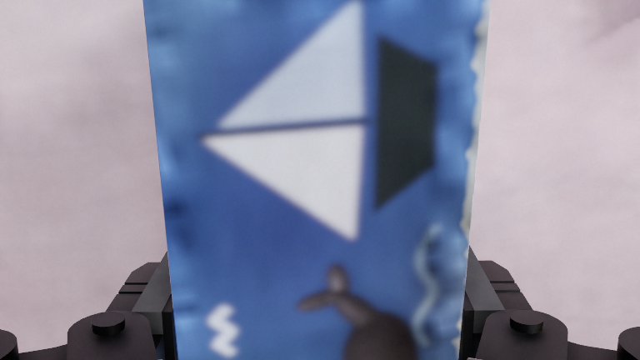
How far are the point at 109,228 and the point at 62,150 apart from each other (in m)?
0.031

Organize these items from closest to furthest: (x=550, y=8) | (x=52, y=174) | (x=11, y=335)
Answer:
1. (x=11, y=335)
2. (x=550, y=8)
3. (x=52, y=174)

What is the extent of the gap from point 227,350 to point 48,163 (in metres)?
0.140

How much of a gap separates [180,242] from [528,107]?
0.147 m

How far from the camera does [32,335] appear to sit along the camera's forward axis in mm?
261

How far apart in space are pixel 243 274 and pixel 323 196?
19mm

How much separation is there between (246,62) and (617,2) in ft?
0.504

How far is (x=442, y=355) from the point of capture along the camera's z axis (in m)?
0.121

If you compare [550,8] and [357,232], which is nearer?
[357,232]

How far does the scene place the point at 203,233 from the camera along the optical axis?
0.113 metres

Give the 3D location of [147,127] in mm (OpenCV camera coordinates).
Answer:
(-55, -17, 231)

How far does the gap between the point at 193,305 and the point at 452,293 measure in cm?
4.2

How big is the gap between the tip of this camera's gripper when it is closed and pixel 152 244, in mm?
111

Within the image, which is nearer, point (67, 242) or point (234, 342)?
point (234, 342)

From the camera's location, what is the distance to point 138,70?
224mm

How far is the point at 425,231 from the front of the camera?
4.44 inches

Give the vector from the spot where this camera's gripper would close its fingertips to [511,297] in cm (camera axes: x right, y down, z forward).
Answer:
(3.5, -0.2, -2.0)

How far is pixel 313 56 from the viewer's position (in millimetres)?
103

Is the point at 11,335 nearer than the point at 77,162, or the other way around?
the point at 11,335

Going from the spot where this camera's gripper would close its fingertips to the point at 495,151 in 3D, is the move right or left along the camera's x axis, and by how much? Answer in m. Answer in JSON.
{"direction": "right", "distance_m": 0.056}

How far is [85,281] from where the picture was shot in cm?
25.3

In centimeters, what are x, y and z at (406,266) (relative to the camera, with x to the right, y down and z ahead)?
(1.4, 1.4, 11.5)

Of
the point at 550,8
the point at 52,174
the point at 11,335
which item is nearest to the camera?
the point at 11,335

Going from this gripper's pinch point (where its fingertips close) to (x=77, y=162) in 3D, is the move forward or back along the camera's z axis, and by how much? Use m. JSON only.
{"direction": "forward", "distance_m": 0.084}

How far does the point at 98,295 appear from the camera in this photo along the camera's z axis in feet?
0.836

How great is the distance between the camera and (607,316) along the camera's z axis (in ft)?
0.844

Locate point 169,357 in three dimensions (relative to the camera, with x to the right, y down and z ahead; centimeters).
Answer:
(-2.5, 2.9, 12.0)
